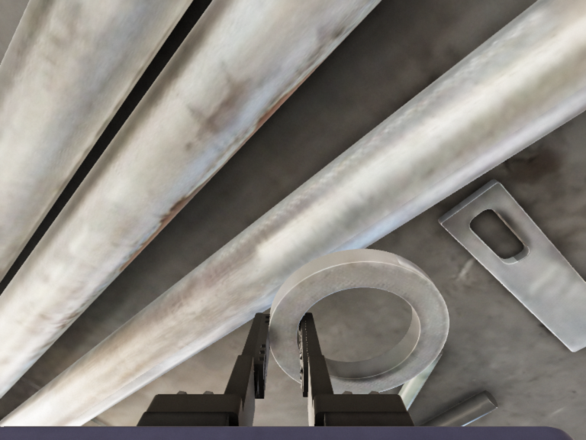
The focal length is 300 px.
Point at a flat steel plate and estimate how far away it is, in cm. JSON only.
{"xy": [563, 312], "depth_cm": 22.4}
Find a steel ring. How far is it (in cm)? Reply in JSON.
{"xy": [393, 280], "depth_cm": 13.3}
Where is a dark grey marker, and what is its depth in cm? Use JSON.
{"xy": [467, 415], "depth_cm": 27.2}
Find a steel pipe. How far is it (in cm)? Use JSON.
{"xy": [533, 72], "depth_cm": 12.3}
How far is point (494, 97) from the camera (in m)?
0.129
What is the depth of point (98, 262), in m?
0.192
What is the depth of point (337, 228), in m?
0.161
